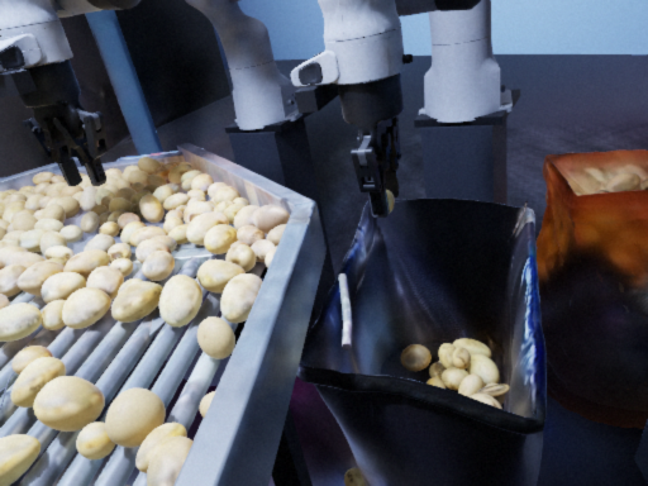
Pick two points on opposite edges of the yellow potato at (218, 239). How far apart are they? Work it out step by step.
True size ≈ 4.5 cm
Edges: (208, 250), (232, 226)
Size in pixels = √((232 - 208)² + (250 - 226)²) = 34 px
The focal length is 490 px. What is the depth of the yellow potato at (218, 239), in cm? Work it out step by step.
Distance = focal length · true size / size in pixels = 490 · 4.5 / 34 = 64.9 cm
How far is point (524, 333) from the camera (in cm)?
56.6
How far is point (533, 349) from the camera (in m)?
0.532
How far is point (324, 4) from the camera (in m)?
0.520
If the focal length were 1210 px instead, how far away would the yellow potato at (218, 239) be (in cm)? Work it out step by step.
Distance = focal length · true size / size in pixels = 1210 · 4.5 / 34 = 160.1 cm
